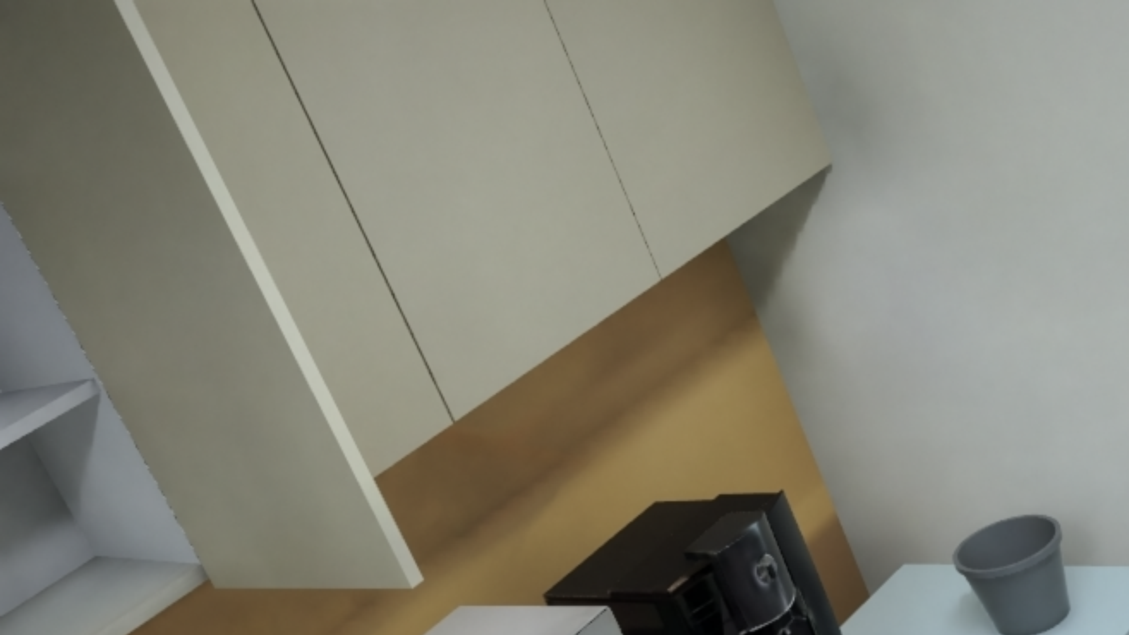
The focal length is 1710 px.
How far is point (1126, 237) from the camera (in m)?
2.632
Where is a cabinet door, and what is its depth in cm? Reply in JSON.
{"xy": [136, 241], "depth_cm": 180.3}
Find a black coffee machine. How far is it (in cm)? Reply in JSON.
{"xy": [733, 616], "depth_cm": 250.9}
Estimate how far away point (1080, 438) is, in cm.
289.3
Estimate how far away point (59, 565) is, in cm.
228.8
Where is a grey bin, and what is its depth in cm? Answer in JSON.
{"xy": [1021, 548], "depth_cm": 296.8}
